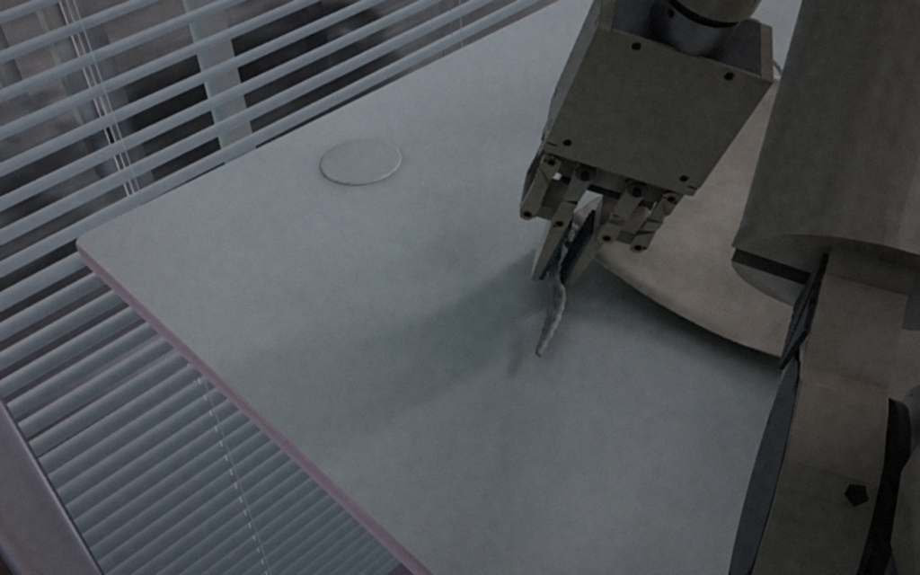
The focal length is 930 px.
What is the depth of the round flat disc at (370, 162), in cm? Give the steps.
Real size ≈ 6.2 cm
Endpoints: (319, 162), (400, 162)
Size in pixels = 400 - 319 = 81 px
Distance from the camera = focal length · real size / size in pixels = 930 · 6.2 / 81 = 71.2 cm
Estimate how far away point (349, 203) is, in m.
0.665
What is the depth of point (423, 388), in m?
0.527
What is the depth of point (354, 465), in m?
0.488
